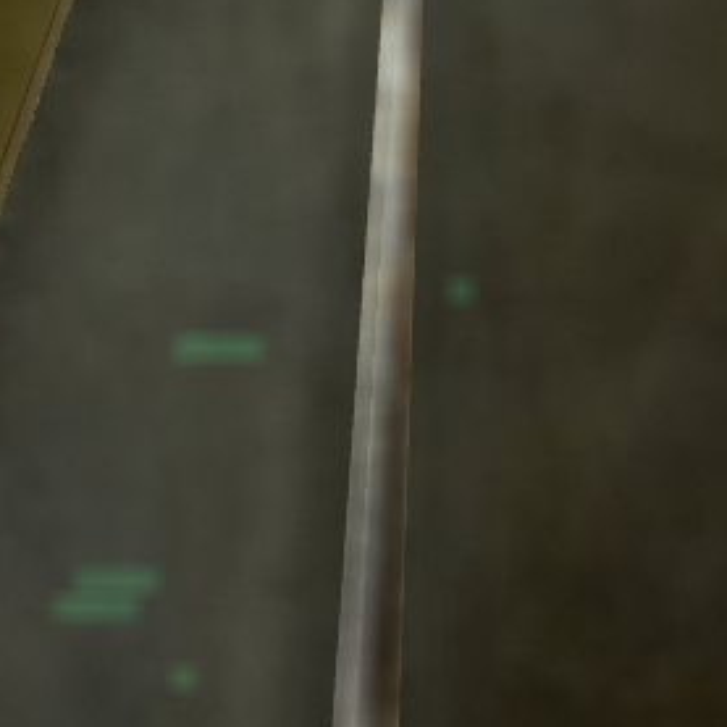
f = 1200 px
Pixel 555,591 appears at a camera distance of 8 inches.
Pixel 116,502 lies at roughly 8 inches from the camera.
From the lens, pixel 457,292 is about 9 inches away.
